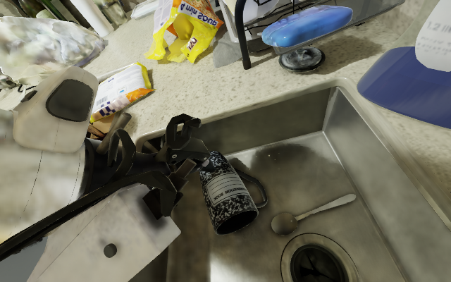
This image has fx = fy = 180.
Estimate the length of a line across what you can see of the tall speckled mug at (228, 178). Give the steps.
Real size ≈ 15.8 cm
Endpoints: (220, 153), (245, 226)
Apparent size = √((245 - 220)² + (226 - 153)²) = 77 px
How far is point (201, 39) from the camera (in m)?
0.444
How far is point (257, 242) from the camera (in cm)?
33.3
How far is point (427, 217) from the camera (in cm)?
19.6
